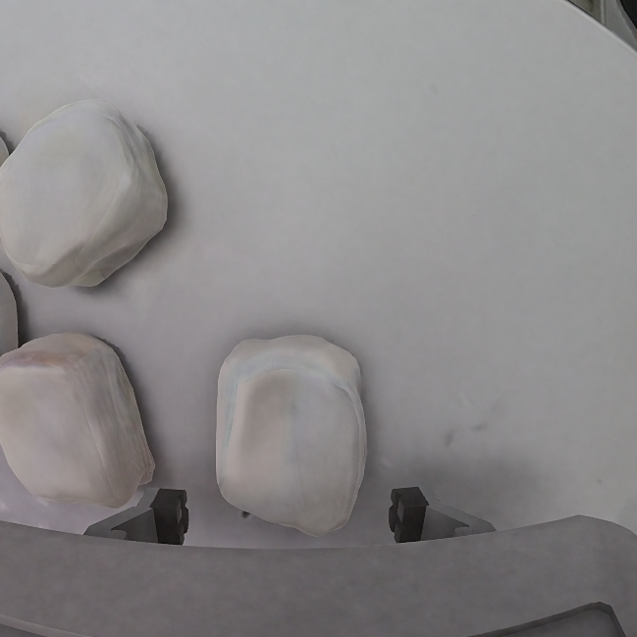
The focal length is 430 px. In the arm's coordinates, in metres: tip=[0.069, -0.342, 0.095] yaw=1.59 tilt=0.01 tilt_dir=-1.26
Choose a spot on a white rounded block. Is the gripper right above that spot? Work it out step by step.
White rounded block: pixel (291, 453)
Where the gripper would land: (287, 467)
Offset right in the image ≈ 0.001 m
Offset up in the image ≈ 0.005 m
Image right, in the arm's axes = (cos(yaw), sin(yaw)) = (cos(1.59), sin(1.59)) = (-0.019, 1.000)
Image up, in the arm's axes = (-sin(yaw), cos(yaw)) = (-1.000, -0.019)
Move = offset right × image right + offset up × image up = 0.001 × (-0.019, 1.000) + 0.005 × (-1.000, -0.019) = (-0.005, 0.001) m
Target = tip + move = (0.069, -0.342) + (-0.005, 0.001) = (0.064, -0.341) m
Distance to move = √((-0.005)² + 0.001²) = 0.005 m
Lined up (within 0.02 m)? 0.005 < 0.02, so yes
